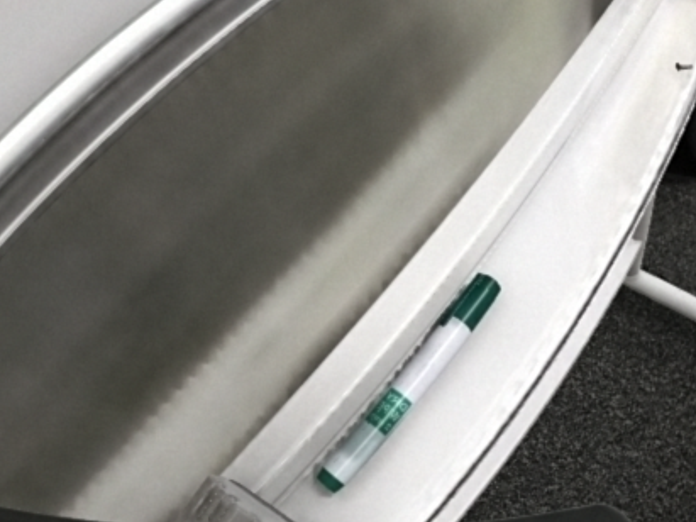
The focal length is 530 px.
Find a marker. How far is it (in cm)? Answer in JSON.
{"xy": [398, 397], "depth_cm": 26.4}
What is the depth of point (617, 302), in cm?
89.9
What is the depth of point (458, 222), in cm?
30.2
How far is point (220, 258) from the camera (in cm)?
57.9
